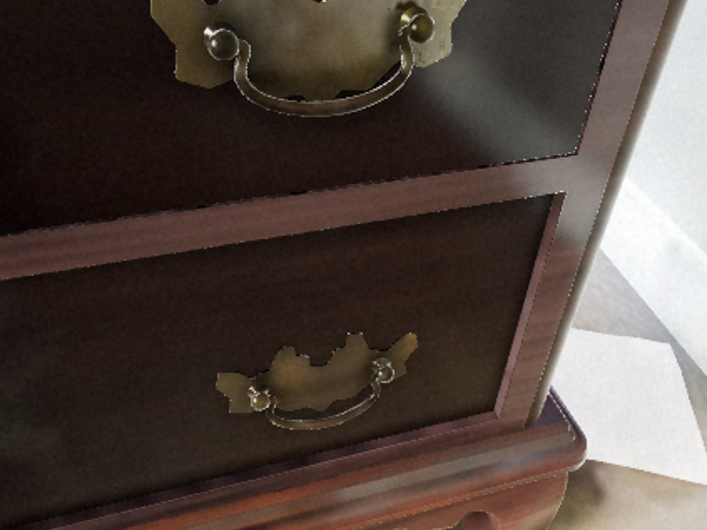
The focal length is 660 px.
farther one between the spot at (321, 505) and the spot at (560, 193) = spot at (321, 505)
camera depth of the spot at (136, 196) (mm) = 226
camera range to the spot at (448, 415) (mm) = 383
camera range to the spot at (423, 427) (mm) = 383
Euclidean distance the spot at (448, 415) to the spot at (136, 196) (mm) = 231
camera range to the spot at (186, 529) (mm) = 358
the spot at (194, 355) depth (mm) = 290
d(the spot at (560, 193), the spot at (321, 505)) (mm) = 217
